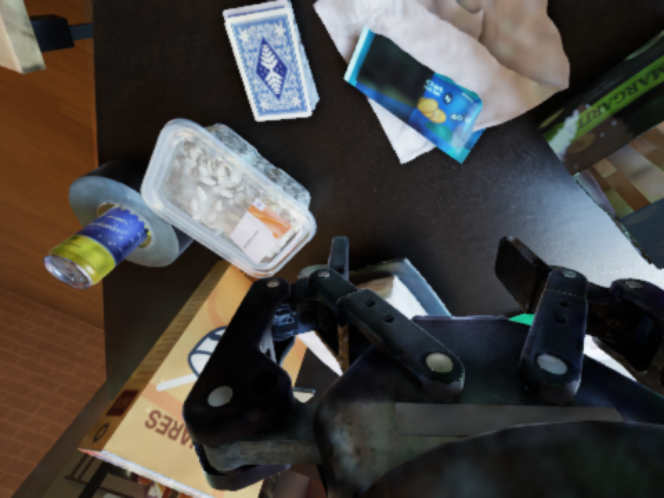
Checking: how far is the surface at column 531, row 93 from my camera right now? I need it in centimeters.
roughly 24.9 cm
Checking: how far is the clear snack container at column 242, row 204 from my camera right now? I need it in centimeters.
roughly 35.3 cm
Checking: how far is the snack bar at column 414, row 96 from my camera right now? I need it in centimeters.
roughly 28.2 cm
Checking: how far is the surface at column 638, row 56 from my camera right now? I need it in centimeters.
roughly 22.7 cm
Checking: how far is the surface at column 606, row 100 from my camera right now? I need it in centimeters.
roughly 22.3 cm
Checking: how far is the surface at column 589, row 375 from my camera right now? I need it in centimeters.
roughly 7.2 cm
